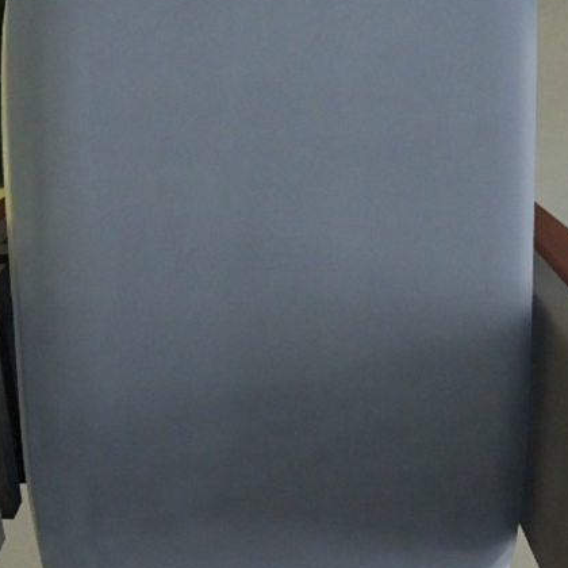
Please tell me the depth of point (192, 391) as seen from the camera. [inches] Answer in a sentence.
I'd estimate 2.0 inches.
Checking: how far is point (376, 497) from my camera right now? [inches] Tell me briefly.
Somewhere near 2.1 inches.
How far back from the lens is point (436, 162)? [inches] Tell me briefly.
Roughly 1.8 inches.
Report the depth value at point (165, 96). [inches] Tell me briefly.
1.8 inches or so.
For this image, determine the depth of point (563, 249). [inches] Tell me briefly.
Maybe 2.3 inches.
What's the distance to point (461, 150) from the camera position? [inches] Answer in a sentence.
That's 1.8 inches.
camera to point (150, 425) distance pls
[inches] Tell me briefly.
Roughly 2.0 inches.
